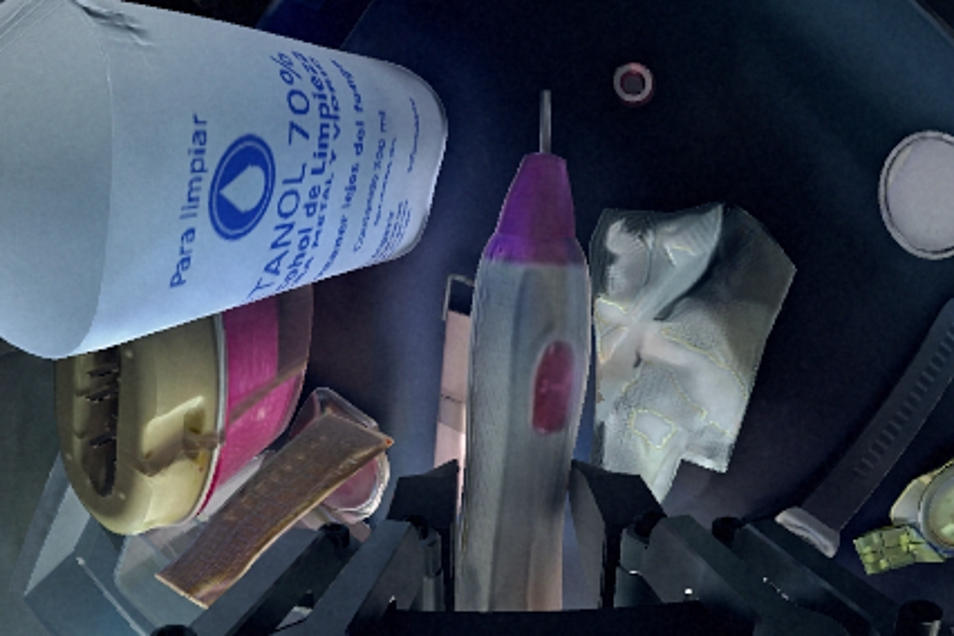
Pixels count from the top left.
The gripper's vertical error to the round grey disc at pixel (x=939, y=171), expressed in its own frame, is 89 millimetres up.
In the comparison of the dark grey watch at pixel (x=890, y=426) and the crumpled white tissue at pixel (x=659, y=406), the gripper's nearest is the crumpled white tissue.
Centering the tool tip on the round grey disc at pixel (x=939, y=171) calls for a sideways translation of 151 millimetres right.
